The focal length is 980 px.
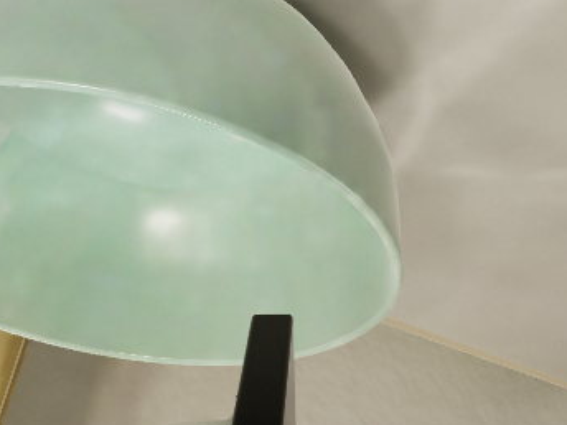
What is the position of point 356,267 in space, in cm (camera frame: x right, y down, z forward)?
(2.1, 1.6, 28.1)

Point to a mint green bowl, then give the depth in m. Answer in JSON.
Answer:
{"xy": [35, 101], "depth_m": 0.304}

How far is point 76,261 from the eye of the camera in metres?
0.322

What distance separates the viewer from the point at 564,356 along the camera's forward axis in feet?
1.499

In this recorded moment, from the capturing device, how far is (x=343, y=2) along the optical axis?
268mm

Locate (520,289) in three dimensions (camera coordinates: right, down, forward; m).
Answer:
(0.099, 0.032, 0.402)

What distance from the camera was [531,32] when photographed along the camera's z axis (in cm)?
26.7

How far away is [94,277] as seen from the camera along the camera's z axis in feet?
1.059

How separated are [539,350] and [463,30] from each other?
8.99 inches

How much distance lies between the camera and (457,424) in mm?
710

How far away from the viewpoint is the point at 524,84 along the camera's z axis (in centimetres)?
28.7

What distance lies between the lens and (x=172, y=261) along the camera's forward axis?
32.5cm
